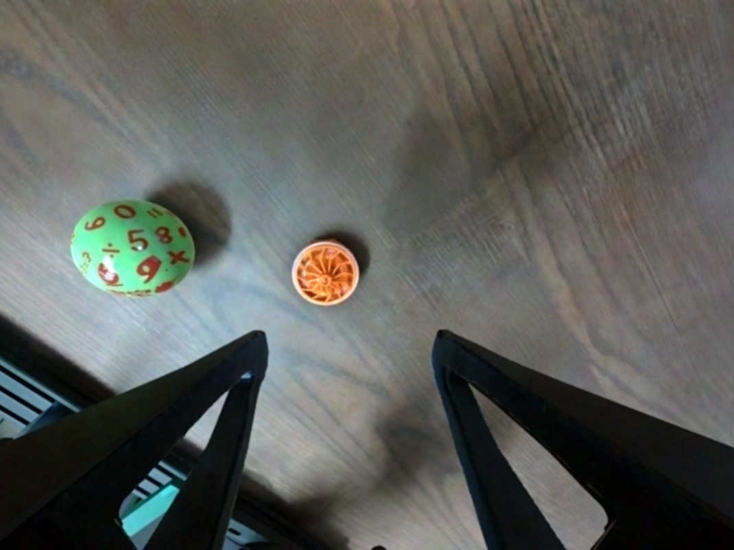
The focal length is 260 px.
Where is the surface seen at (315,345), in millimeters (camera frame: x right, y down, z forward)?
(-53, 67, 241)

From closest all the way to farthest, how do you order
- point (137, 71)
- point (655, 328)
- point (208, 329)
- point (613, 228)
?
point (137, 71), point (208, 329), point (613, 228), point (655, 328)

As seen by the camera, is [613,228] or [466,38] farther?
[613,228]

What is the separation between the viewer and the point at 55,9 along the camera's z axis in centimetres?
13.9

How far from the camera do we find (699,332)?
298 mm

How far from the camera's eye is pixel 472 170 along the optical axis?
8.33 inches

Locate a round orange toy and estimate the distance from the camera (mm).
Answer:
(329, 271), 187 mm

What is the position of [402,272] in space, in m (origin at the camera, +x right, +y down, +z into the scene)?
(0.027, -0.002, 0.230)

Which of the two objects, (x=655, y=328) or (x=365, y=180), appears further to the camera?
(x=655, y=328)

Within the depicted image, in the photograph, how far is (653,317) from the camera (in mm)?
284

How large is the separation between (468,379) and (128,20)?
0.27m

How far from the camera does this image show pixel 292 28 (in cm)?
16.3

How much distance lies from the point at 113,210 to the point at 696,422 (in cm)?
60.2

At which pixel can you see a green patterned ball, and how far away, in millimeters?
[124,252], 133 millimeters

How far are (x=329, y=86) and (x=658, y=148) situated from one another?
25.8cm

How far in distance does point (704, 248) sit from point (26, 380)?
1.971 ft

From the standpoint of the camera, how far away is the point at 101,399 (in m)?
0.22

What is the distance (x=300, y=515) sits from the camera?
0.32 m

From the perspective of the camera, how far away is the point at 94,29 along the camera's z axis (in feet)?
0.48
